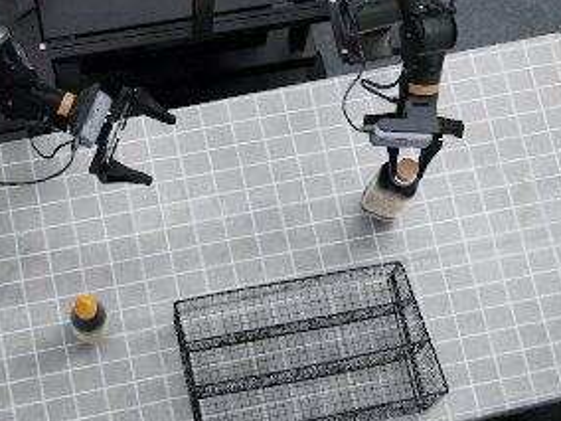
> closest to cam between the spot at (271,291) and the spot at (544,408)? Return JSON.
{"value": "spot at (271,291)"}
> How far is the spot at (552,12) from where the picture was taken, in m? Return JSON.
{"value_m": 3.26}
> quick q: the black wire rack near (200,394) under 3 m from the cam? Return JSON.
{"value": true}
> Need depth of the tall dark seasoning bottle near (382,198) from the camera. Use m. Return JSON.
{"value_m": 2.19}
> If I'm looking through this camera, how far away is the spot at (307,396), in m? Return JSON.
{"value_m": 2.20}
